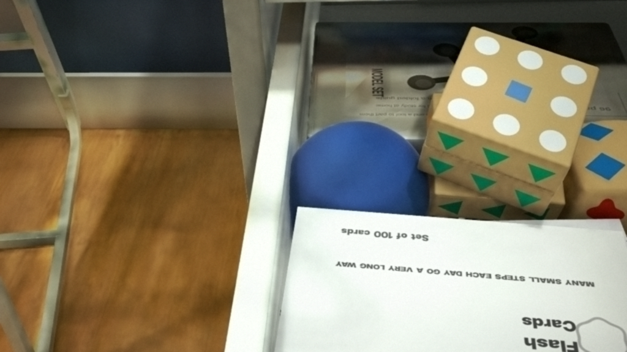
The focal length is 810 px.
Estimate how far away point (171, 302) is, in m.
1.036
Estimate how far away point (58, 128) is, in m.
1.344
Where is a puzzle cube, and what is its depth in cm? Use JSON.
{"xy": [474, 137], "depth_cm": 31.5}
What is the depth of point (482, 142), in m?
0.315
